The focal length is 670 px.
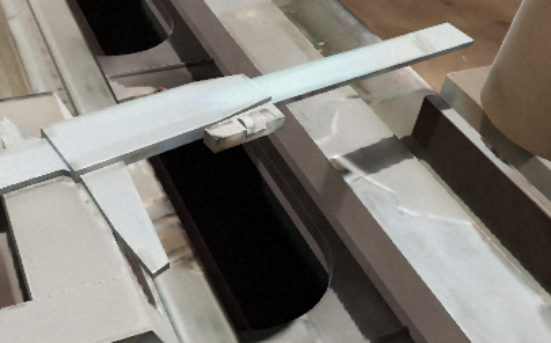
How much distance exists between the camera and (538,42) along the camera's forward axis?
1.041 feet

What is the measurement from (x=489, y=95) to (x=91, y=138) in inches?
8.26

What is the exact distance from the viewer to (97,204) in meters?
0.229

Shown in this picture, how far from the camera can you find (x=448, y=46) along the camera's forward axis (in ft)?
1.117

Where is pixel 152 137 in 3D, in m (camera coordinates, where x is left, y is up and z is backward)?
(0.047, 0.013, -0.253)

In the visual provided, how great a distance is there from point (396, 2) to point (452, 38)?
181.1cm

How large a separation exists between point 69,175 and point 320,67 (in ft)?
0.422

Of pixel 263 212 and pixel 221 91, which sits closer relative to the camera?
pixel 221 91

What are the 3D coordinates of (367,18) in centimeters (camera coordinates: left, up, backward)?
(-26.4, 44.5, -197.7)

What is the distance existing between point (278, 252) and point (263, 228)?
0.094ft

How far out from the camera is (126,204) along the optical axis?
0.229 meters

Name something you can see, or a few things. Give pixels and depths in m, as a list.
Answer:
- vernier caliper (217, 105): 0.274 m

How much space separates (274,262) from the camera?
564mm

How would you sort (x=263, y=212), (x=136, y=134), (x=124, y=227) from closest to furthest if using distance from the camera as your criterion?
(x=124, y=227)
(x=136, y=134)
(x=263, y=212)

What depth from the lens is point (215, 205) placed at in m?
0.672

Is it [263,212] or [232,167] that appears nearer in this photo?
[263,212]

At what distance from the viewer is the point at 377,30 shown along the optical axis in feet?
6.335

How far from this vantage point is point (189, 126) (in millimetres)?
261
